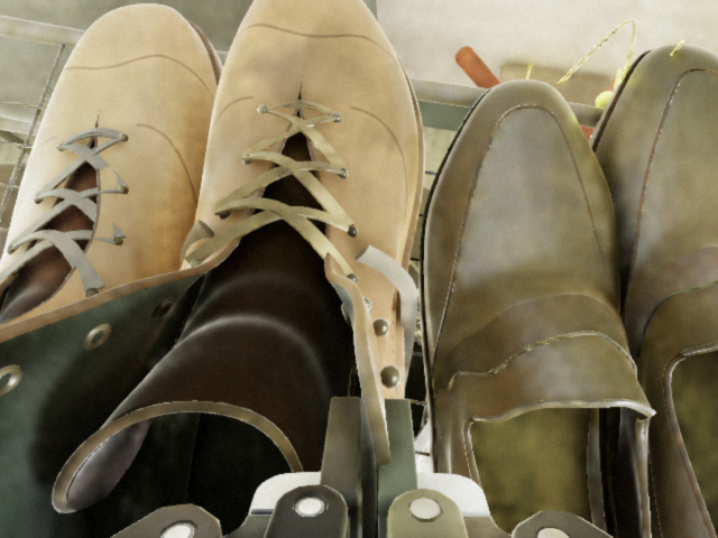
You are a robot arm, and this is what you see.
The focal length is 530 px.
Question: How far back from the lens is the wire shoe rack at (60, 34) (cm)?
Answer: Approximately 36.7 centimeters.

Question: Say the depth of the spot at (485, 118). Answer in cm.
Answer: 28.9 centimeters.

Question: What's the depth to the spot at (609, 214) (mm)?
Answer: I'd estimate 276 millimeters.

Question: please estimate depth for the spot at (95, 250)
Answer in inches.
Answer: That's 8.4 inches.

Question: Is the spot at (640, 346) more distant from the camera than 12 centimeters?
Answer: yes

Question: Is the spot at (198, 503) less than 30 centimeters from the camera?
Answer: yes

